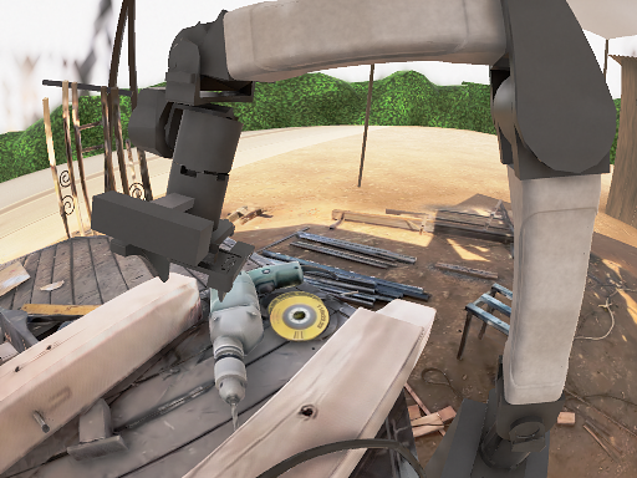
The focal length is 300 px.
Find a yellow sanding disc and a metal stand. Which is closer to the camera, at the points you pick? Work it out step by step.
Yellow sanding disc: pixel (310, 321), depth ~ 50.3 cm
Metal stand: pixel (485, 315), depth ~ 107.3 cm
Compare the depths: 50.3 < 107.3
Closer to the camera: yellow sanding disc
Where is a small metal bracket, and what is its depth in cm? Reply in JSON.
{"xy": [93, 443], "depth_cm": 23.5}
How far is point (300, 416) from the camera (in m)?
0.20
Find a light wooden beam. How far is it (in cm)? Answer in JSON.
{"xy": [95, 342], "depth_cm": 30.2}
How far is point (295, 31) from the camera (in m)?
0.16
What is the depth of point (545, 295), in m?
0.17
